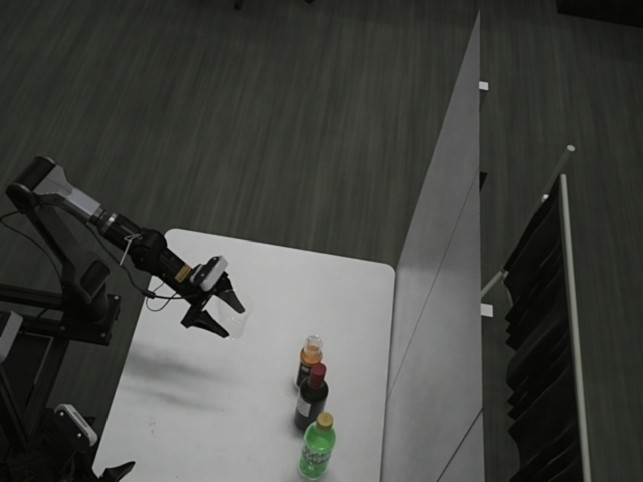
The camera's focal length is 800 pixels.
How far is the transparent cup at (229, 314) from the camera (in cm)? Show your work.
Actual size ≈ 6.5 cm
Edges: (217, 314), (249, 314)
Apparent size = 249 - 217 = 32 px
Distance = focal length · actual size / apparent size = 800 · 6.5 / 32 = 162.5 cm
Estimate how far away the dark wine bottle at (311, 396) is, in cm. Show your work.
Actual size ≈ 6.0 cm
Edges: (298, 393), (326, 400)
Apparent size = √((326 - 298)² + (400 - 393)²) = 29 px
Distance = focal length · actual size / apparent size = 800 · 6.0 / 29 = 165.5 cm
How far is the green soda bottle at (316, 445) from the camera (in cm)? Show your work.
Actual size ≈ 6.0 cm
Edges: (303, 441), (332, 450)
Apparent size = √((332 - 303)² + (450 - 441)²) = 30 px
Distance = focal length · actual size / apparent size = 800 · 6.0 / 30 = 160.0 cm
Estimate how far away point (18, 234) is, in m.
2.903
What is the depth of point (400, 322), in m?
1.813
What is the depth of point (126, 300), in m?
2.785
